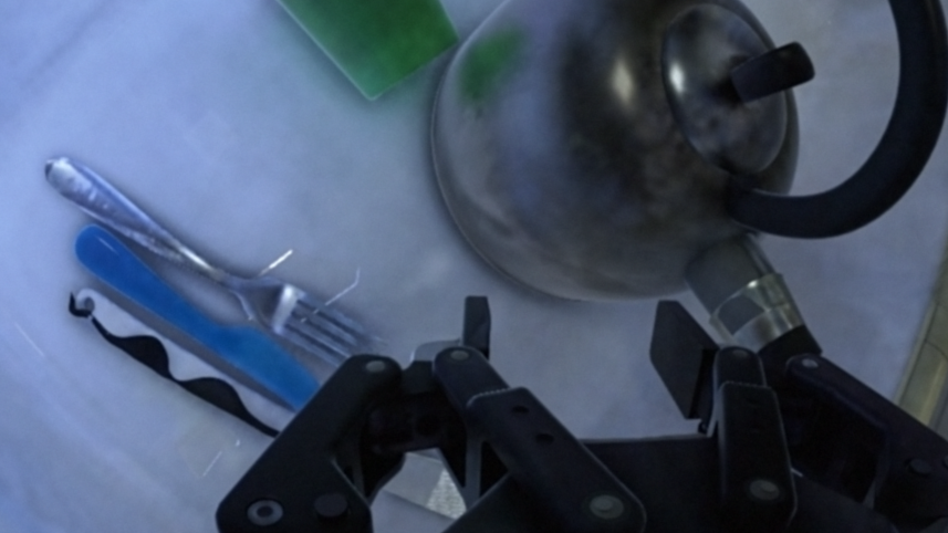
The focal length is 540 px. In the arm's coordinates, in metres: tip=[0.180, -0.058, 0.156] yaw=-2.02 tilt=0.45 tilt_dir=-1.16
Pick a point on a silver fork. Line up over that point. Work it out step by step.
Silver fork: at (74, 179)
Going straight down, the gripper lands at: (450, 298)
Error right in the picture: about -0.213 m
Error up in the picture: about 0.054 m
Picture right, in the arm's axes = (cos(yaw), sin(yaw)) = (cos(-2.02), sin(-2.02)) = (-0.434, -0.901)
Picture up, in the arm's axes = (-sin(yaw), cos(yaw)) = (0.901, -0.434)
Move = error right * picture right + error up * picture up = -0.213 * (-0.434, -0.901) + 0.054 * (0.901, -0.434) = (0.141, 0.168) m
Target = tip + move = (0.180, -0.058) + (0.141, 0.168) = (0.321, 0.110) m
Length of the move = sqrt(0.141^2 + 0.168^2) = 0.219 m
Lined up already (within 0.02 m)? 0.219 >= 0.02, so no
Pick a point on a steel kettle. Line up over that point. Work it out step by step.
Steel kettle: at (510, 123)
Going straight down, the gripper lands at: (450, 298)
Error right in the picture: about -0.002 m
Error up in the picture: about 0.077 m
Picture right, in the arm's axes = (cos(yaw), sin(yaw)) = (cos(-2.02), sin(-2.02)) = (-0.434, -0.901)
Picture up, in the arm's axes = (-sin(yaw), cos(yaw)) = (0.901, -0.434)
Move = error right * picture right + error up * picture up = -0.002 * (-0.434, -0.901) + 0.077 * (0.901, -0.434) = (0.070, -0.032) m
Target = tip + move = (0.180, -0.058) + (0.070, -0.032) = (0.250, -0.090) m
Length of the move = sqrt(0.070^2 + (-0.032)^2) = 0.077 m
Lined up already (within 0.02 m)? 0.077 >= 0.02, so no
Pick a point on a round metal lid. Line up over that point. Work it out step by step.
Round metal lid: at (706, 85)
Going straight down, the gripper lands at: (450, 298)
Error right in the picture: about 0.061 m
Error up in the picture: about 0.090 m
Picture right, in the arm's axes = (cos(yaw), sin(yaw)) = (cos(-2.02), sin(-2.02)) = (-0.434, -0.901)
Picture up, in the arm's axes = (-sin(yaw), cos(yaw)) = (0.901, -0.434)
Move = error right * picture right + error up * picture up = 0.061 * (-0.434, -0.901) + 0.090 * (0.901, -0.434) = (0.055, -0.094) m
Target = tip + move = (0.180, -0.058) + (0.055, -0.094) = (0.235, -0.152) m
Length of the move = sqrt(0.055^2 + (-0.094)^2) = 0.109 m
Lined up already (within 0.02 m)? 0.109 >= 0.02, so no
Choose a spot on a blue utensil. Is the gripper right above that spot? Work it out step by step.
Blue utensil: at (178, 312)
Going straight down, the gripper lands at: (450, 298)
Error right in the picture: about -0.146 m
Error up in the picture: about -0.012 m
Picture right, in the arm's axes = (cos(yaw), sin(yaw)) = (cos(-2.02), sin(-2.02)) = (-0.434, -0.901)
Picture up, in the arm's axes = (-sin(yaw), cos(yaw)) = (0.901, -0.434)
Move = error right * picture right + error up * picture up = -0.146 * (-0.434, -0.901) + (-0.012) * (0.901, -0.434) = (0.053, 0.137) m
Target = tip + move = (0.180, -0.058) + (0.053, 0.137) = (0.233, 0.079) m
Length of the move = sqrt(0.053^2 + 0.137^2) = 0.147 m
Lined up (within 0.02 m)? 0.147 >= 0.02, so no
